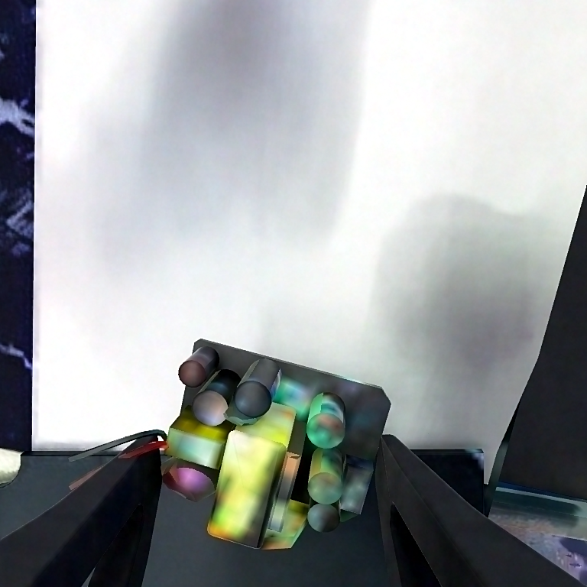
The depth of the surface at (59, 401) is 6.8 inches.
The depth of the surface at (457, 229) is 5.7 inches.
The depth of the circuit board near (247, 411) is 3.7 inches.
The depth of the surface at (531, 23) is 5.2 inches.
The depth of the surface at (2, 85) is 6.1 inches.
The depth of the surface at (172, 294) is 6.3 inches.
